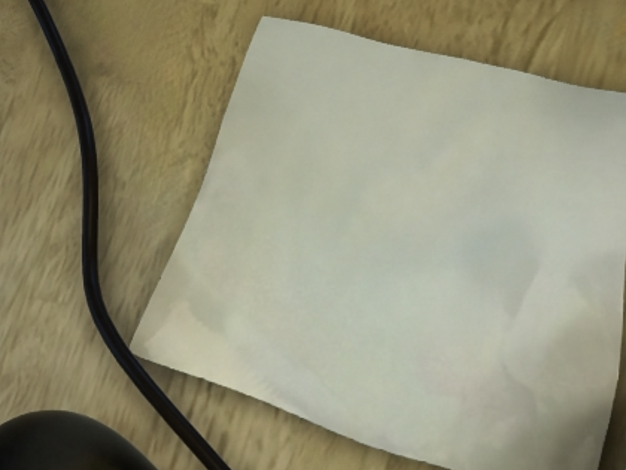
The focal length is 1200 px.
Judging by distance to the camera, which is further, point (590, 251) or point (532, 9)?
point (532, 9)

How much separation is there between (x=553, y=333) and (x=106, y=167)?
187 mm

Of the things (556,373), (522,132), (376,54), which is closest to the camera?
(556,373)

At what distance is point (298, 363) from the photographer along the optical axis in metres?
0.408

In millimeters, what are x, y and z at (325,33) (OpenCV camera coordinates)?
(5, -75, 451)

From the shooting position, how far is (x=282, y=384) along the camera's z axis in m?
0.407

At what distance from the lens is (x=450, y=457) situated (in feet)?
1.252

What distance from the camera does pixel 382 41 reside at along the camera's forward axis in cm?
45.0

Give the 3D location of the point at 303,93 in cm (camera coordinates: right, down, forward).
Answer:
(-0.4, -5.2, 44.5)

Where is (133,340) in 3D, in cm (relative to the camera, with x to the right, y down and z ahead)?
(-6.4, 3.8, 42.9)

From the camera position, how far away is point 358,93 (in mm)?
438

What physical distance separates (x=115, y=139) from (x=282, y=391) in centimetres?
13.0

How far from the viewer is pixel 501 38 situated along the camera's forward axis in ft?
1.428

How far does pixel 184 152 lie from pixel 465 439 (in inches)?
6.23

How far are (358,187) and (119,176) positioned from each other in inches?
3.90

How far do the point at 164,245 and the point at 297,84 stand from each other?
0.077 meters

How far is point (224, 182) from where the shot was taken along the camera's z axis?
17.46 inches

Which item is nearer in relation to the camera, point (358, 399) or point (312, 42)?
point (358, 399)

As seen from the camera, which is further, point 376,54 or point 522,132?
point 376,54

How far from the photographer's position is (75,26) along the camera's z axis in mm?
496

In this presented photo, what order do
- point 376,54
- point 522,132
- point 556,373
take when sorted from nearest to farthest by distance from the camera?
point 556,373
point 522,132
point 376,54

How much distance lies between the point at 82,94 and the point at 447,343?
174 mm

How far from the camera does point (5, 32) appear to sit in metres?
0.507
